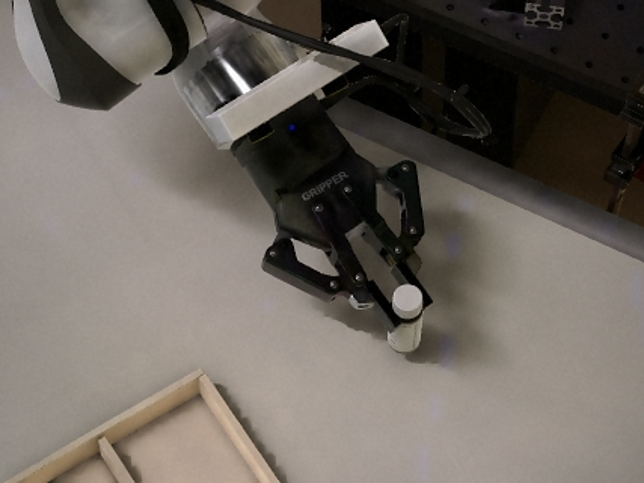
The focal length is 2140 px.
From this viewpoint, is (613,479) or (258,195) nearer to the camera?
(613,479)

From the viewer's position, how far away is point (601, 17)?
5.498 feet

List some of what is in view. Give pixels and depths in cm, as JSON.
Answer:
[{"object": "white vial", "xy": [406, 343], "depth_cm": 156.7}]

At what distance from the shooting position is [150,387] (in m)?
1.599

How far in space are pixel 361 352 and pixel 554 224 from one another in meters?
0.184

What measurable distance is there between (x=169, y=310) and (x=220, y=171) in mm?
127

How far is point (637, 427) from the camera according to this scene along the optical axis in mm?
1570

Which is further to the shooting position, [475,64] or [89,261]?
[475,64]

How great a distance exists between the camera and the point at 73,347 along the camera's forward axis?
161.7cm

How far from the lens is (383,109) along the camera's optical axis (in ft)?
6.387

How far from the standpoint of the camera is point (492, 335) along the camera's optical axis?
1.610m

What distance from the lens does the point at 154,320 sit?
1625 mm

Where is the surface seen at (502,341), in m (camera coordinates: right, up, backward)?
(0.136, -0.075, -1.607)

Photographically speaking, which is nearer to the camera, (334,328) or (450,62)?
(334,328)

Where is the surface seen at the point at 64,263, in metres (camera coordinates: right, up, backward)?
(-0.199, -0.017, -1.652)

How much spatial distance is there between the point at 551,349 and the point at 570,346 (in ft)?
0.049

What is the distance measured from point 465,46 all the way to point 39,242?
369mm

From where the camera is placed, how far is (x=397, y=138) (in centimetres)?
169.8
